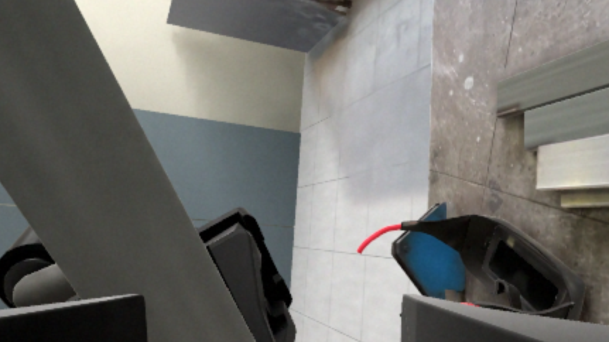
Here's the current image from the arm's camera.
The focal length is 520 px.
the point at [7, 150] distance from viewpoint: 5.5 inches
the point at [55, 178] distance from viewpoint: 5.8 inches
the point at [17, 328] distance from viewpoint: 2.5 inches
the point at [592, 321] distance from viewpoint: 16.0 inches
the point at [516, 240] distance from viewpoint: 18.8 inches
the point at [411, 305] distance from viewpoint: 3.5 inches
